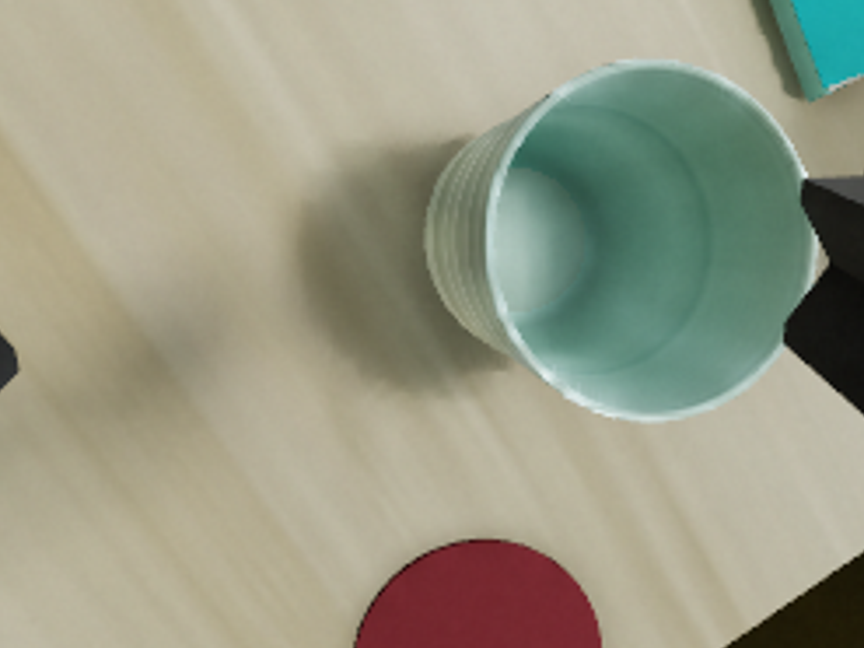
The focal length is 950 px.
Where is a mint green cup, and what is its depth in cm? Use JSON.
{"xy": [561, 246], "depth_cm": 32.2}
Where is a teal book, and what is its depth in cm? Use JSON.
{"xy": [834, 33], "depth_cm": 31.6}
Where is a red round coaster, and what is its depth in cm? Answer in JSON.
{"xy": [505, 632], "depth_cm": 34.0}
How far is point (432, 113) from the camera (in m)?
0.311
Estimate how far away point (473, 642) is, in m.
0.338
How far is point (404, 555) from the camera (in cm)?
33.2
